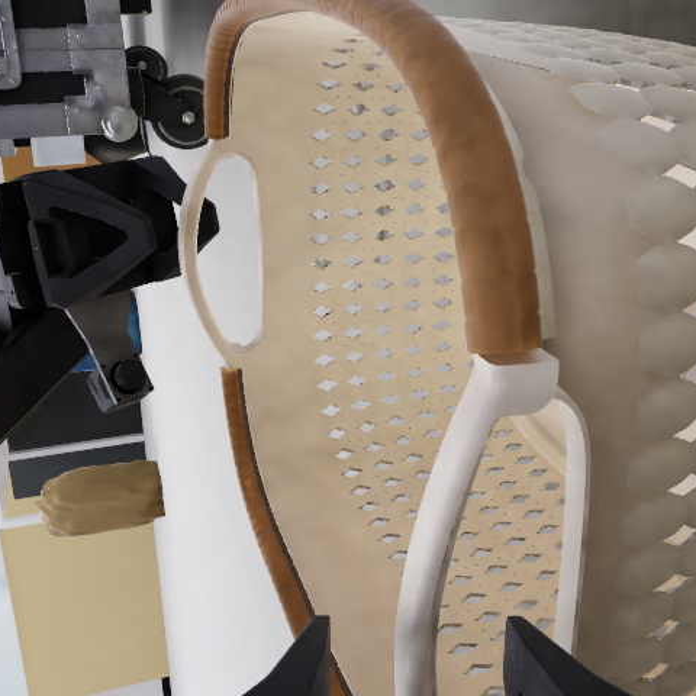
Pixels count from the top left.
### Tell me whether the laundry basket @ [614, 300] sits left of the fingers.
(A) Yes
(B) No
B

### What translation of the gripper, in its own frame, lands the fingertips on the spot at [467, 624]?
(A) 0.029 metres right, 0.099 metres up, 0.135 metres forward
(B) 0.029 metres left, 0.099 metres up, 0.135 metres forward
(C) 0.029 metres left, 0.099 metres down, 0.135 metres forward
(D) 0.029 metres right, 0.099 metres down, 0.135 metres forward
D

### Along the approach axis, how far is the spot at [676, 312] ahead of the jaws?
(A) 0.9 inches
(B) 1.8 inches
A

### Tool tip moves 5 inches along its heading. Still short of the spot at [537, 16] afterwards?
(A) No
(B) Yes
B

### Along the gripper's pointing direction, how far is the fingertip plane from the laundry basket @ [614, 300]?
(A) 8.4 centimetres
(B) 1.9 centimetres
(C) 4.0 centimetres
B

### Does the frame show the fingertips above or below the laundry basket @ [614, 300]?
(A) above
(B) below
B

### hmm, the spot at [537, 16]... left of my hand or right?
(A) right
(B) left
A

